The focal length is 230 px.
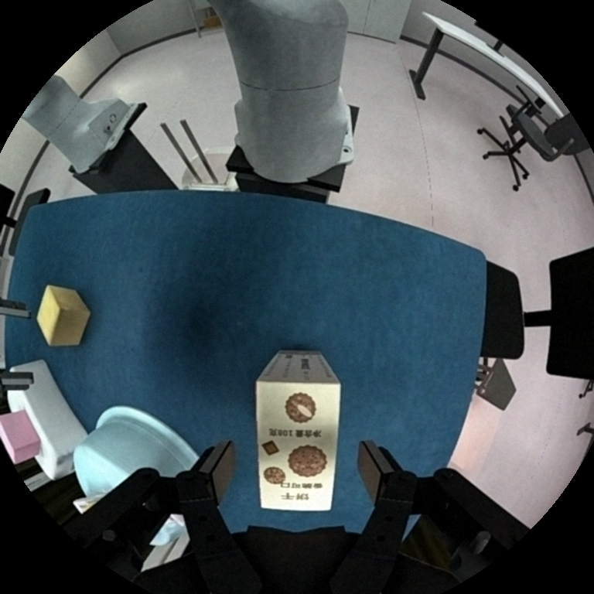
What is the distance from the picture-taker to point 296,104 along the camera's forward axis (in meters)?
0.164

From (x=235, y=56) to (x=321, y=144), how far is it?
0.146 meters

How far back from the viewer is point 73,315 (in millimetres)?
234

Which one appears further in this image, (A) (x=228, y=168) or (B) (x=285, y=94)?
(A) (x=228, y=168)

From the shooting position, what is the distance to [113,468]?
15.1 cm

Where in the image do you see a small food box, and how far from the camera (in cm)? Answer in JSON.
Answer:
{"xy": [282, 438], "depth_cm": 11.4}

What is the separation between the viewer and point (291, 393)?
11.7 cm

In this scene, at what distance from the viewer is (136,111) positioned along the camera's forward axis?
1.024ft

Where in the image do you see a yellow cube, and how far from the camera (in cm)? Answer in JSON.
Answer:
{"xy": [60, 326], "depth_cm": 21.1}

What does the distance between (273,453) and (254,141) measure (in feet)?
1.031

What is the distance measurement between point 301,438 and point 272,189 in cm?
31.5

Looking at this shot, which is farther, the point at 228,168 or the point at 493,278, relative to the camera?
the point at 493,278

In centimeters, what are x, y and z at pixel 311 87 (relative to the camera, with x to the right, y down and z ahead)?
(1.3, -19.2, 14.5)

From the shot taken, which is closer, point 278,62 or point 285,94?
point 278,62

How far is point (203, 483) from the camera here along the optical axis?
6.3cm

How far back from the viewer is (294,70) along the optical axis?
124mm

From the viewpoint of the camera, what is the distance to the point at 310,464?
0.364ft

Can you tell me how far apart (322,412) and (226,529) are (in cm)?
8.5

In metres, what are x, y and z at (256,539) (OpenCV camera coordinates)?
(-0.012, 0.072, 0.039)
